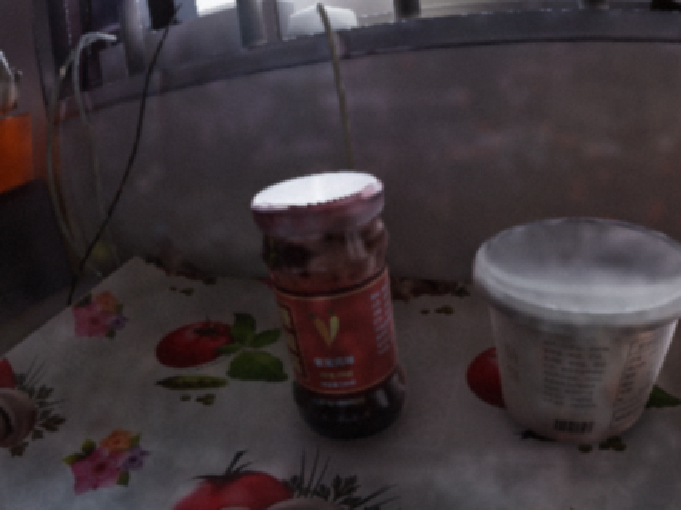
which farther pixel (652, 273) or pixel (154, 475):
Pixel (154, 475).
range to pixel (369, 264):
220mm.
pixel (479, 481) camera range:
210mm.
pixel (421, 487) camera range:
213mm.
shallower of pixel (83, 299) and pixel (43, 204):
Pixel (83, 299).
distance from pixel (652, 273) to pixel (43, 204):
606mm.
